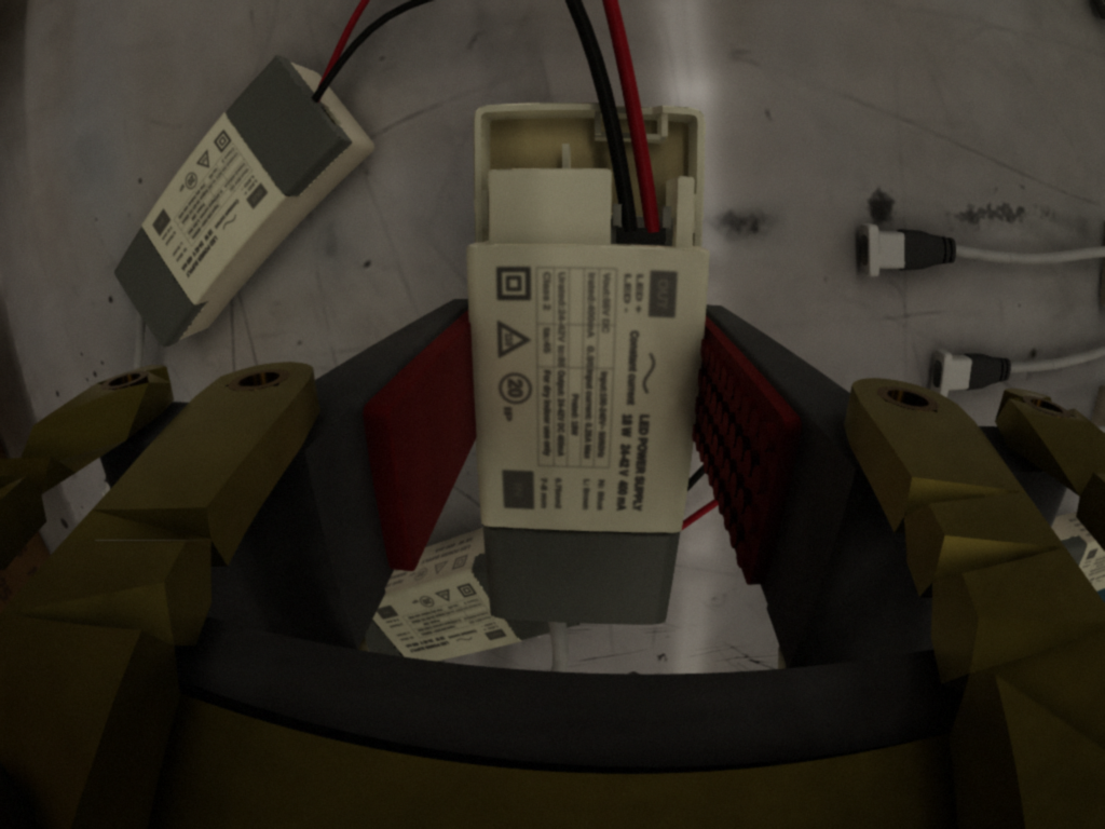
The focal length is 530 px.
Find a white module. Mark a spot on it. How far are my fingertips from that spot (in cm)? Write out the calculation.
Where the fingertips would meet: pixel (586, 359), depth ≈ 10.5 cm
White module: pixel (540, 261), depth ≈ 8.3 cm
Ahead = object depth - fingertip depth = 8.3 - 10.5 = -2.2 cm
Right of the fingertips ≈ -0.9 cm
Down from the fingertips ≈ -1.3 cm
Total distance = √(ahead² + right² + down²) = √((-2.2)² + (-0.9)² + (-1.3)²) = 2.7 cm
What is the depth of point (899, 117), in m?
0.136
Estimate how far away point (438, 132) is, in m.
0.153
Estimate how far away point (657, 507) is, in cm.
9.8
